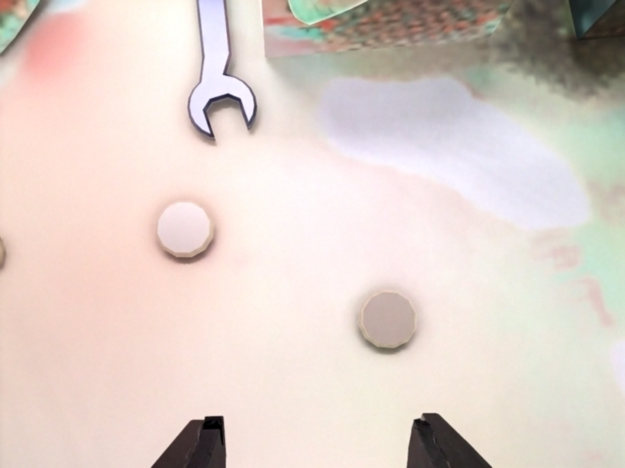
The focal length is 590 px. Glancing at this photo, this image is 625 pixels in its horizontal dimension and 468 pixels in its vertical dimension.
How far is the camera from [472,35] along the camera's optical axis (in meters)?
0.182

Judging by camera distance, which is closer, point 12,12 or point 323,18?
point 323,18

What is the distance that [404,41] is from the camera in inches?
7.11

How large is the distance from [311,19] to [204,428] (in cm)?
9.7

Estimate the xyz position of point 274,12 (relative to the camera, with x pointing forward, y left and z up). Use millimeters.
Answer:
(157, 10, 59)

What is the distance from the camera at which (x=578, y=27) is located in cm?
17.8

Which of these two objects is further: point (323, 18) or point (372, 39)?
point (372, 39)

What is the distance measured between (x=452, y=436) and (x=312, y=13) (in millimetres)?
100

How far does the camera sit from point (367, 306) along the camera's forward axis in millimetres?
164

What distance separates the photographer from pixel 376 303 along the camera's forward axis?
16.4 cm

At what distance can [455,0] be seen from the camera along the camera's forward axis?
0.530ft

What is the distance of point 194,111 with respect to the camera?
0.173 m

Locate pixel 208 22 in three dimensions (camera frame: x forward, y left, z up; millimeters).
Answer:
(178, 31, 64)

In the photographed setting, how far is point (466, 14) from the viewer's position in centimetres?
17.0

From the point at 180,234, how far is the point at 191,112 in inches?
1.44

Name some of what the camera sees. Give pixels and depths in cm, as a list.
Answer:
- wrench (219, 56): 17.6 cm
- light grey button (387, 320): 16.3 cm

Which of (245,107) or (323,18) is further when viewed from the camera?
(245,107)

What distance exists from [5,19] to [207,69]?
6.0 cm
